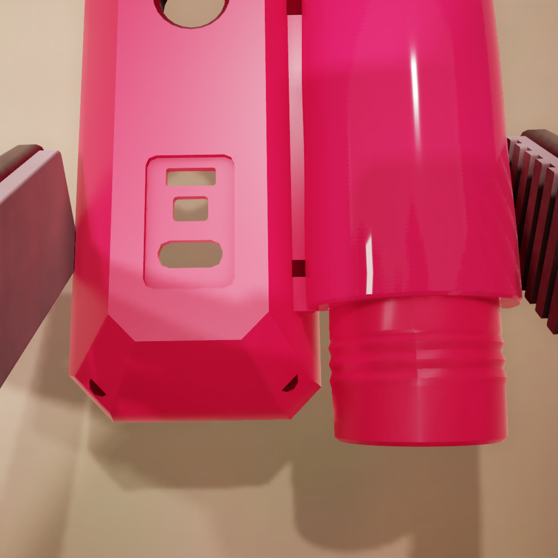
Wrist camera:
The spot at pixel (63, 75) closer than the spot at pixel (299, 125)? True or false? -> false
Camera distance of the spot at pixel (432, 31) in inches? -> I'd estimate 3.4 in.
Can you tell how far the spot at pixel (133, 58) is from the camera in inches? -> It's roughly 3.7 in from the lens.
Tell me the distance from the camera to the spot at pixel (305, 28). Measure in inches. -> 3.8 in, roughly.
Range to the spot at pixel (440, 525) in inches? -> I'd estimate 4.7 in.
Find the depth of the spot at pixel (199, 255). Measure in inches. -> 5.1 in or so.
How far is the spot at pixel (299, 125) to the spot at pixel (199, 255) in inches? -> It comes to 1.6 in.
